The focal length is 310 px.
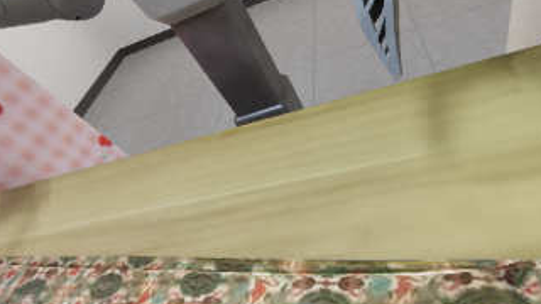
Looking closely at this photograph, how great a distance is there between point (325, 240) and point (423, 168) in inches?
4.17

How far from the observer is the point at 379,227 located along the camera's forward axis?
238mm

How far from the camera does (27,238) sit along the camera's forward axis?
1.539 feet

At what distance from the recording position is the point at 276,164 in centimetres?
34.1

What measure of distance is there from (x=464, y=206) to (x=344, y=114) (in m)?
0.166

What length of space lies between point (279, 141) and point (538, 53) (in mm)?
280

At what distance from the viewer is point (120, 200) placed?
16.96 inches

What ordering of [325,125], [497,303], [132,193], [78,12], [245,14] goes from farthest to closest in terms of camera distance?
[78,12], [245,14], [132,193], [325,125], [497,303]

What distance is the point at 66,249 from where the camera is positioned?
16.30 inches

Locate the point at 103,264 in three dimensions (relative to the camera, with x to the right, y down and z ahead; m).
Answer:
(-0.171, 0.121, 0.362)

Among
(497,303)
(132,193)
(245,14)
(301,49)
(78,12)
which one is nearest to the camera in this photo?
(497,303)

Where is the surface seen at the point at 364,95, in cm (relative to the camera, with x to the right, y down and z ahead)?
(11.2, -6.5, 34.9)

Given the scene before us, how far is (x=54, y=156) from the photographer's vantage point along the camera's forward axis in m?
0.851

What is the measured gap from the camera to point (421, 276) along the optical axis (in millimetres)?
197

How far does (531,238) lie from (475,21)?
1695mm

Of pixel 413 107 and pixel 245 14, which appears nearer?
pixel 413 107

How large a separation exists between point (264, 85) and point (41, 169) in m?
0.579

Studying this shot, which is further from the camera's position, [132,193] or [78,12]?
[78,12]

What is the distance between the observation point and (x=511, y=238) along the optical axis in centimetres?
18.6

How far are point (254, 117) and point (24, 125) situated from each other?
1.785 ft

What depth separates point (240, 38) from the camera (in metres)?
0.533

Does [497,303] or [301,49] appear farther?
[301,49]

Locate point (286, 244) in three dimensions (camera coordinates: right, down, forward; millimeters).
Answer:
(17, 81, 270)
